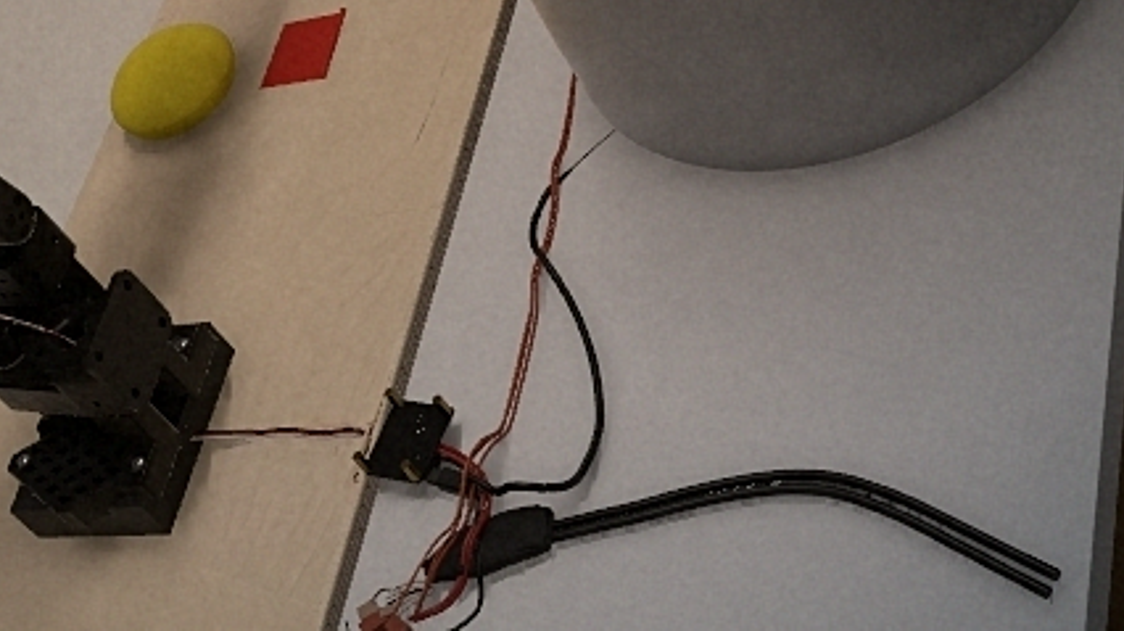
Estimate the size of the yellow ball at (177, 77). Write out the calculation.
Real size ≈ 7.6 cm
Opposite edges: (111, 111), (233, 50)
Apparent size = sqrt((233 - 111)^2 + (111 - 50)^2) = 136 px
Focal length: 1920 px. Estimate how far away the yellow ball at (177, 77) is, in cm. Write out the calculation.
Distance from the camera = focal length * real size / apparent size = 1920 * 7.6 / 136 = 107.3 cm
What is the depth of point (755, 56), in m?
0.776
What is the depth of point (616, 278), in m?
0.836
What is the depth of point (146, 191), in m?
1.033
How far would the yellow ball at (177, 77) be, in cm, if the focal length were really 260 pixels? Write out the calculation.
Distance from the camera = focal length * real size / apparent size = 260 * 7.6 / 136 = 14.5 cm
